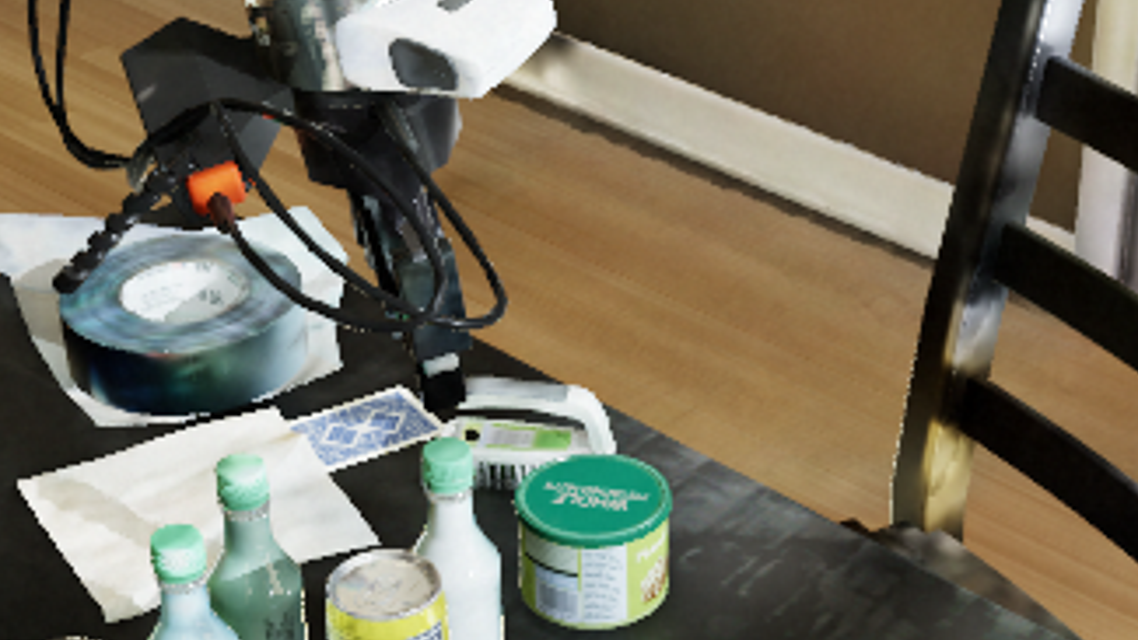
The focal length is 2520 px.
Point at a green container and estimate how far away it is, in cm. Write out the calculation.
Position in the image: (565, 494)
Edge pixels: (514, 500), (672, 500)
Size in pixels = 672 - 514 = 158 px
Real size ≈ 8.8 cm
Depth = focal length × real size / size in pixels = 2520 × 8.8 / 158 = 140.4 cm
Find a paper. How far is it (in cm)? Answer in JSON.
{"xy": [22, 239], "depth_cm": 173.5}
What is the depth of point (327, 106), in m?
1.10
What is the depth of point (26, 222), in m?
1.75
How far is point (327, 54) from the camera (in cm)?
107.4
